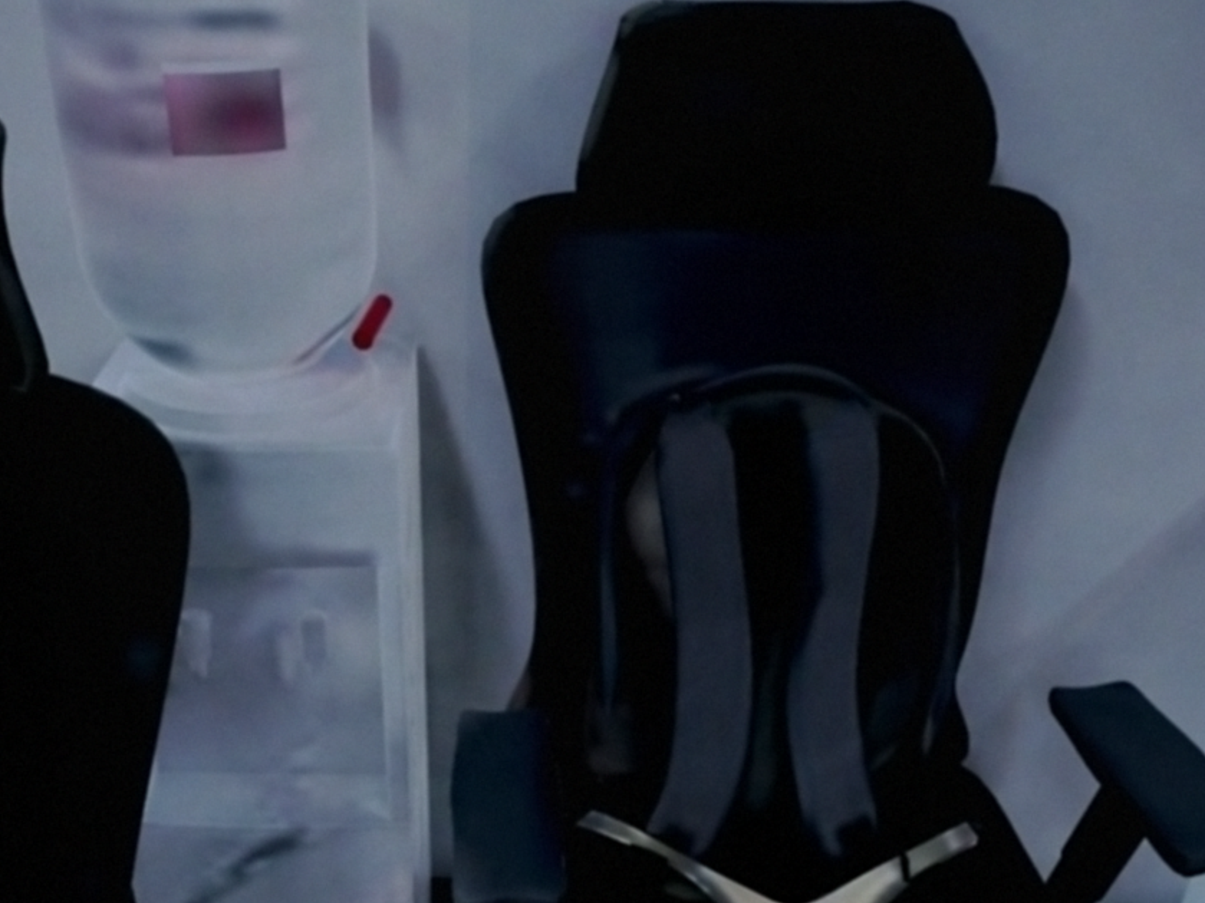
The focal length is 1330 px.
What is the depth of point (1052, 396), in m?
1.355
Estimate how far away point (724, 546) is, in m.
1.150
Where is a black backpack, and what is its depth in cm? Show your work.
Location: (813, 688)
Edge pixels: (599, 614), (956, 656)
Size in pixels = sqrt((956 - 599)**2 + (656 - 614)**2) = 359 px
Physical size ~ 33.4 cm
Depth = focal length * physical size / size in pixels = 1330 * 33.4 / 359 = 123.7 cm
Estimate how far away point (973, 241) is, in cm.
119.4
